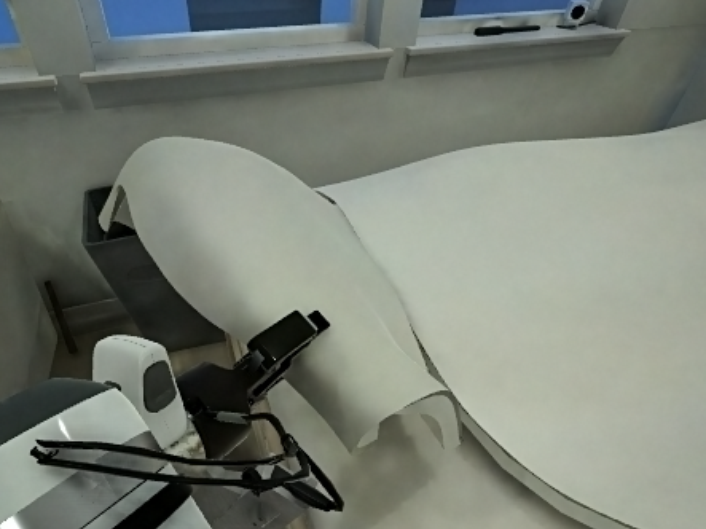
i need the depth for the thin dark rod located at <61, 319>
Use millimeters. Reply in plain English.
The distance from the camera to the thin dark rod located at <61, 319> is 1420mm.
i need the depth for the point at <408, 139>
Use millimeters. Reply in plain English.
The distance from the camera to the point at <408, 139> is 1670mm.
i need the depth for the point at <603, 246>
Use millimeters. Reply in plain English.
The distance from the camera to the point at <603, 246> is 912mm.
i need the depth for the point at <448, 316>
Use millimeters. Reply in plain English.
The distance from the camera to the point at <448, 316> is 750mm.
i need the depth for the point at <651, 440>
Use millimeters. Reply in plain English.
The distance from the camera to the point at <651, 440> is 667mm.
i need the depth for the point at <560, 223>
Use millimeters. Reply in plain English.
The distance from the camera to the point at <560, 223> is 957mm.
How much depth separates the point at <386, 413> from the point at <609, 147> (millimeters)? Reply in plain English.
Subtracting the depth of the point at <386, 413> from that of the point at <609, 147> gives 849mm.
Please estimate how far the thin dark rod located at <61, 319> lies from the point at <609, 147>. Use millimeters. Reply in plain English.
Taking depth into account, the thin dark rod located at <61, 319> and the point at <609, 147> are 1783mm apart.
